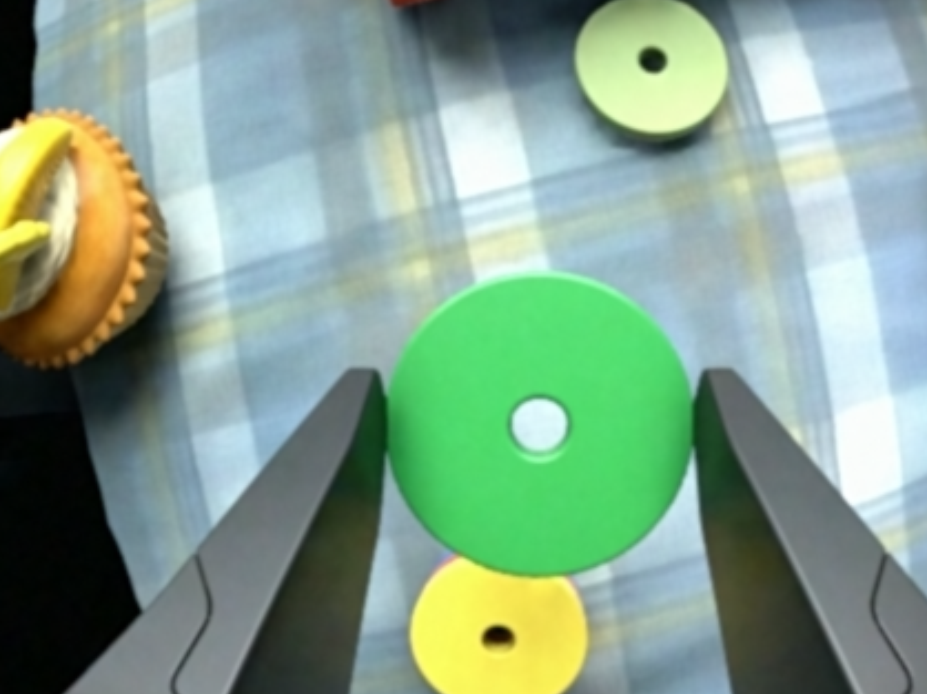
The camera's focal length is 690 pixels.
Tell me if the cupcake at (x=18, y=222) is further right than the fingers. nope
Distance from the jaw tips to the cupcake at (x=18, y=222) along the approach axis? Close to 1.6 inches.
